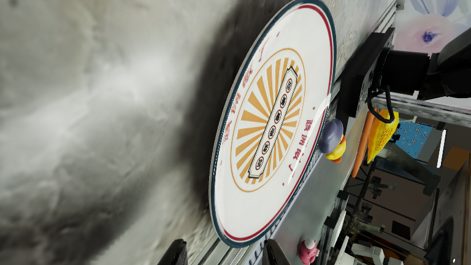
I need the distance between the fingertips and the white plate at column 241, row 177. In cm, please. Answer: 7.1
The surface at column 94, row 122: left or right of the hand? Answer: left
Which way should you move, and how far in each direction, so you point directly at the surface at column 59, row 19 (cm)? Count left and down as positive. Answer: 4.3, -8.4
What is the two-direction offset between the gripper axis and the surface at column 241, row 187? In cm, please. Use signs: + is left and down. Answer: -0.8, 2.5
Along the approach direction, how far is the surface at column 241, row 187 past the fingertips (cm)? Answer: 6.8
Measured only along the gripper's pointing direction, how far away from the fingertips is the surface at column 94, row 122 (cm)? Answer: 0.9
